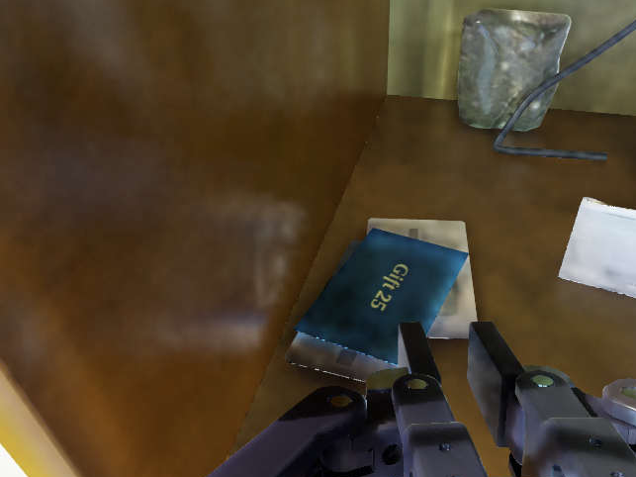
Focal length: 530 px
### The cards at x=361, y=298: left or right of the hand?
Left!

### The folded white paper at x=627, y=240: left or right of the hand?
Right!

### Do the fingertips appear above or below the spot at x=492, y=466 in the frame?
In the frame, the fingertips are above the spot at x=492, y=466.

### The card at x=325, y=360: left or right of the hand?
Left!

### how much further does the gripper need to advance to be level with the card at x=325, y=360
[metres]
0.042 metres more.

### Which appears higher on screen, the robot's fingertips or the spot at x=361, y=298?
The spot at x=361, y=298 is higher in the photo.

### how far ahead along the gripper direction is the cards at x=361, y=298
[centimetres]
That'd be 7.3 centimetres.

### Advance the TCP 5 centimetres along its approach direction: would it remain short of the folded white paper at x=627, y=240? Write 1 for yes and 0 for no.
1

